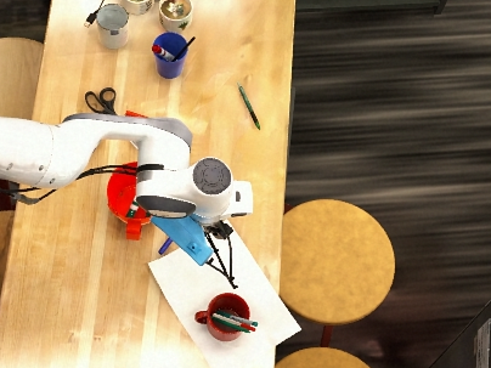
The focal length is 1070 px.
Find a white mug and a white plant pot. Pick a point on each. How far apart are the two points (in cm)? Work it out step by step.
White mug: at (109, 35), depth: about 248.4 cm
White plant pot: at (170, 7), depth: about 255.7 cm
Offset in the image plane: about 15.6 cm
Depth offset = 255.7 - 248.4 = 7.3 cm
Total distance = sqrt(offset in the image plane^2 + depth offset^2) = sqrt(15.6^2 + 7.3^2) = 17.2 cm
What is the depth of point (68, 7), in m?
2.592
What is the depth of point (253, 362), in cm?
226.0
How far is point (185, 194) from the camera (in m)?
1.920
